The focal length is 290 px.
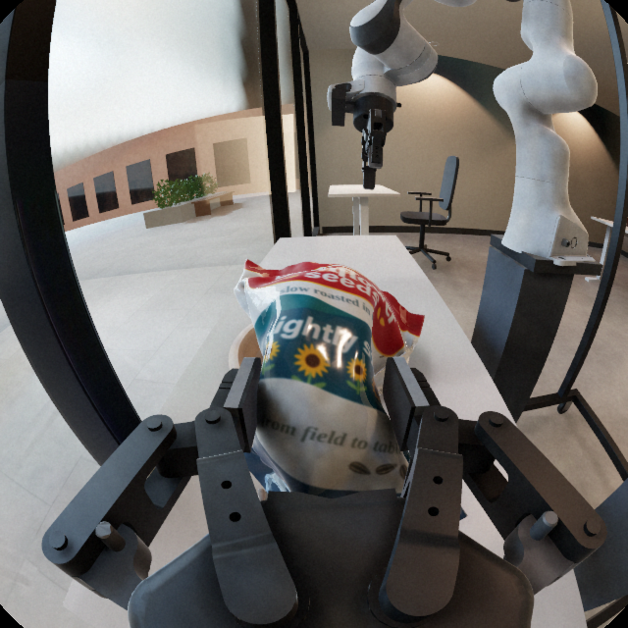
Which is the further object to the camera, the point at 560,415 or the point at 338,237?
the point at 560,415

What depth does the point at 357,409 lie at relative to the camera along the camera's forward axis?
0.341 ft

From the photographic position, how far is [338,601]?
0.04m

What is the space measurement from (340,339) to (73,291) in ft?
0.83

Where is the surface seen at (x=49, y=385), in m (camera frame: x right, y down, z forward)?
(-0.289, 0.078, 0.224)

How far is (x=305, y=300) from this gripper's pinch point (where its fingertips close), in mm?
36

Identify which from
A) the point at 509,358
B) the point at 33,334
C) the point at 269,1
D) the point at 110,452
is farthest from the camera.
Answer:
the point at 269,1

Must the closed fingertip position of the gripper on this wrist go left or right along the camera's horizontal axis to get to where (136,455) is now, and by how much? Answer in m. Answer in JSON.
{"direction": "left", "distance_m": 0.054}

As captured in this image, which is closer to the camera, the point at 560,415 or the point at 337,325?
the point at 337,325

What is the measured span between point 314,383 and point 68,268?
25.4cm

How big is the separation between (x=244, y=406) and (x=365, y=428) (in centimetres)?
4.4

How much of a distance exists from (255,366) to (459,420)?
8.0 centimetres

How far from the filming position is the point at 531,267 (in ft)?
1.35

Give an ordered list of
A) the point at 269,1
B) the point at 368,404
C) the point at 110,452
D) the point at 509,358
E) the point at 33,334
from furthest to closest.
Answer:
the point at 269,1 > the point at 509,358 > the point at 110,452 > the point at 33,334 > the point at 368,404

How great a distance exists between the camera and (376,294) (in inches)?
6.36

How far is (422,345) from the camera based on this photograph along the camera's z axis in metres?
0.38

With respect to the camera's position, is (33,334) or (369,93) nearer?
(33,334)

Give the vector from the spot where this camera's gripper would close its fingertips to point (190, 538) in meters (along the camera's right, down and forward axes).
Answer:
(-0.099, 0.143, 0.040)

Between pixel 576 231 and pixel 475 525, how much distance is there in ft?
1.77

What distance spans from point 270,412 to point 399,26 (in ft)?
1.79

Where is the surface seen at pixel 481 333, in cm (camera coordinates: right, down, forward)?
(38.6, 4.4, 60.5)

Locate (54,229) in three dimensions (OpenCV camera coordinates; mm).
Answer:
(-228, -74, 180)

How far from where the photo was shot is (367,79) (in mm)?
409

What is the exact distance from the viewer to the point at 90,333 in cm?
23.4

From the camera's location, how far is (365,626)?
0.03 m

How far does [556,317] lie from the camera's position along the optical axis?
1.515 feet

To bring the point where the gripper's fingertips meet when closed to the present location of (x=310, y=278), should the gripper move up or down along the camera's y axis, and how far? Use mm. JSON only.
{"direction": "up", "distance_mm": 47}
